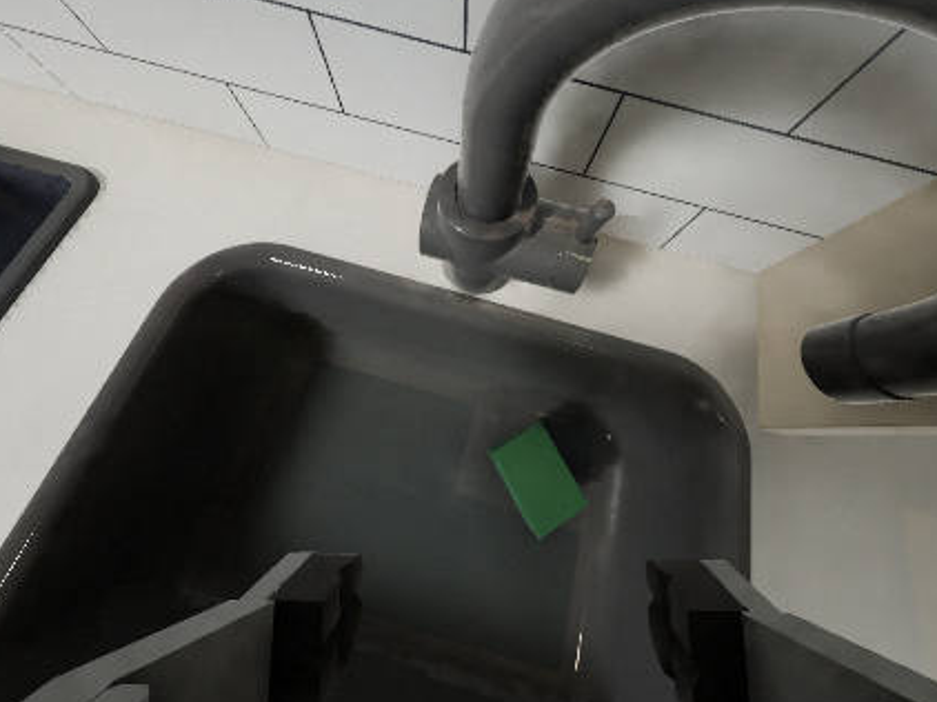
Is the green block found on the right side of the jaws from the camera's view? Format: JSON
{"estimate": true}
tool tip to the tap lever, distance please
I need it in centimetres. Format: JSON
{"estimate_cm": 9}
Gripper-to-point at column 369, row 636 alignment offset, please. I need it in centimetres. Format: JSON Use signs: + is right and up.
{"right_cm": -6, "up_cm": -8}
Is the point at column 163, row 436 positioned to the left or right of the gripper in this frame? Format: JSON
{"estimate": "left"}
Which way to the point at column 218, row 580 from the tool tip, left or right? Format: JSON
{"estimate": "left"}
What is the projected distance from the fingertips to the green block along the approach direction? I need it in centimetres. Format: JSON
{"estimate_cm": 8}
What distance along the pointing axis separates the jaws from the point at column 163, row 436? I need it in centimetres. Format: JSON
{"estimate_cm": 6}
